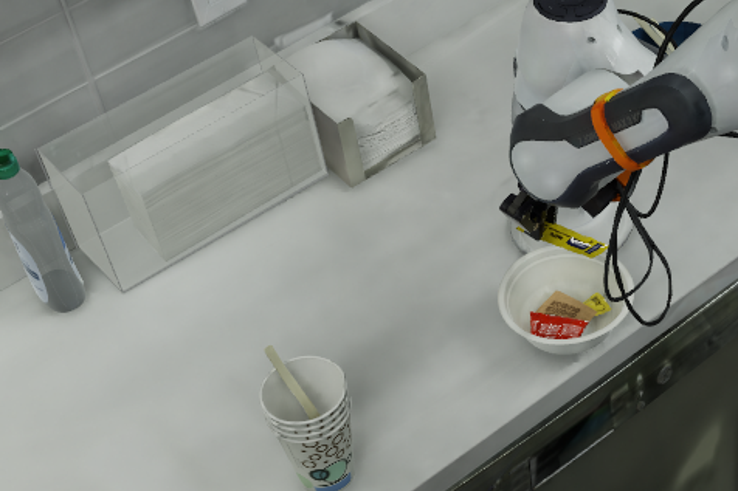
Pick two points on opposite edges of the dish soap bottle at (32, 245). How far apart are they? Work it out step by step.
Actual span ~ 5.5 cm
Opposite edges: (17, 252), (60, 233)
Span in pixels = sqrt((60 - 17)**2 + (252 - 233)**2) = 47 px
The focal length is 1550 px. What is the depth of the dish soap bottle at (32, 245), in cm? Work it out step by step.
Distance = focal length * actual span / span in pixels = 1550 * 5.5 / 47 = 181.4 cm
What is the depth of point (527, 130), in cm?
138.6
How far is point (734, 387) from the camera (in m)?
1.990
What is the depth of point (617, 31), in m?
1.423
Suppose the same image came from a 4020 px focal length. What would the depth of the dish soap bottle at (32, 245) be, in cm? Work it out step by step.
Distance = focal length * actual span / span in pixels = 4020 * 5.5 / 47 = 470.4 cm
